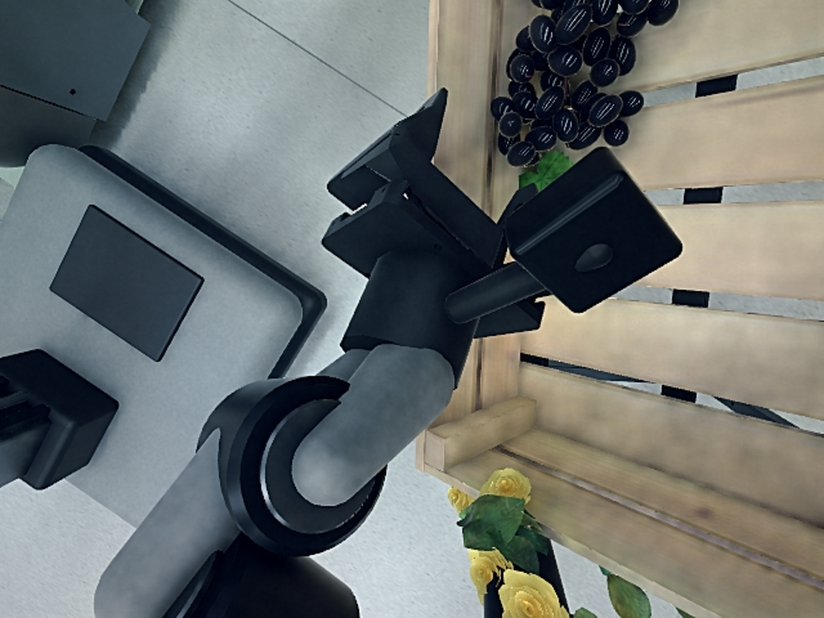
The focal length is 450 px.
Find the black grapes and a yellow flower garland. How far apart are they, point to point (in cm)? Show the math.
Black grapes: at (555, 34), depth ≈ 30.3 cm
Yellow flower garland: at (484, 527), depth ≈ 28.0 cm
Difference across the image ≈ 32.6 cm
Depth difference = 30.3 - 28.0 = 2.3 cm
Distance = sqrt(difference across the image^2 + depth difference^2) = sqrt(32.6^2 + 2.3^2) = 32.7 cm
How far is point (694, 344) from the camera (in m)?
0.328
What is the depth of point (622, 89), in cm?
34.9
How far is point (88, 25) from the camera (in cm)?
66.2
